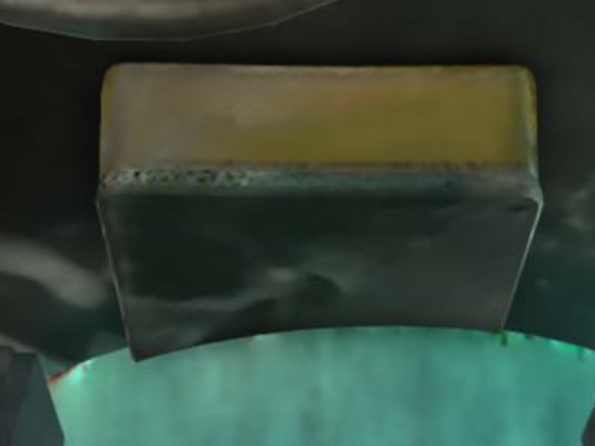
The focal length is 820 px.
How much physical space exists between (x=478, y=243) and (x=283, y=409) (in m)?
0.048

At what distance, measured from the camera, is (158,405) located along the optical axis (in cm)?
16.2

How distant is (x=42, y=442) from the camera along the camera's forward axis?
113 mm

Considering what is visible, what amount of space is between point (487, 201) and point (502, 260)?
16 mm

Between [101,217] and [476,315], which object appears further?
[476,315]

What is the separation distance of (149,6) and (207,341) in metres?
0.067

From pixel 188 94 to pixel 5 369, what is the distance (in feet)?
0.174

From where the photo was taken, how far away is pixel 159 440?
159 millimetres

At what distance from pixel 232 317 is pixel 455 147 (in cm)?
5.3

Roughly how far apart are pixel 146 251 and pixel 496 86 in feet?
0.215

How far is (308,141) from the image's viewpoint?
5.33 inches

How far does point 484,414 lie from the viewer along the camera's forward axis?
0.155 metres

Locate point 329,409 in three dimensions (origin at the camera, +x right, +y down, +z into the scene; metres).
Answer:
(0.006, 0.035, 0.154)

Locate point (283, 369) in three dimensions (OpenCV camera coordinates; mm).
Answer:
(-3, 28, 158)

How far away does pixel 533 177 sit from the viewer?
0.136 meters

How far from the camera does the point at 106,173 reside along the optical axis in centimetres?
13.5

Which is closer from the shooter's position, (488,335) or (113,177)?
(113,177)

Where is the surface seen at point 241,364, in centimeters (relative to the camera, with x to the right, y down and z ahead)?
(-1.1, 2.8, 16.0)

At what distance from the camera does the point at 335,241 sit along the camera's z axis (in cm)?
14.1

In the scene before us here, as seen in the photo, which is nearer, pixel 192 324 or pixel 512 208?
pixel 512 208

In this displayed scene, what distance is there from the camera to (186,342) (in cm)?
16.3
